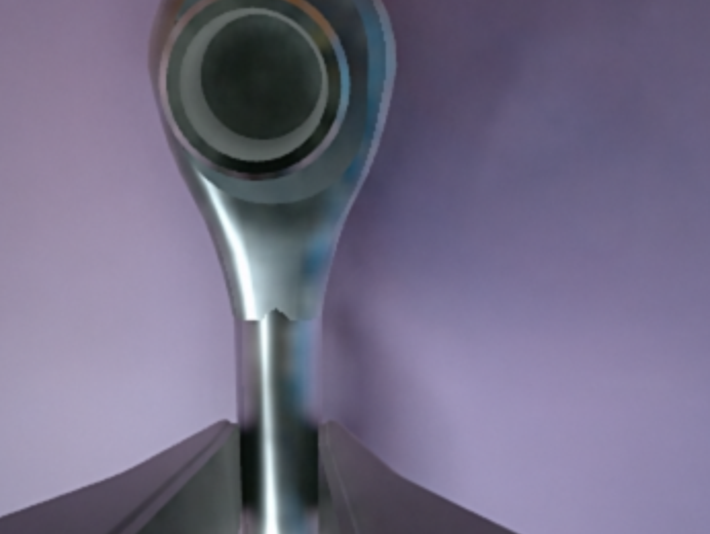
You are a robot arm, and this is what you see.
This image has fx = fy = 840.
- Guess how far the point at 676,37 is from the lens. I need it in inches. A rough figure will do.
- 5 inches
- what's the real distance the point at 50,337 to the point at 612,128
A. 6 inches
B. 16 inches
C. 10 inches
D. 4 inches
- D
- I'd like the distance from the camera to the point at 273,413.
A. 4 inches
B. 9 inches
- A
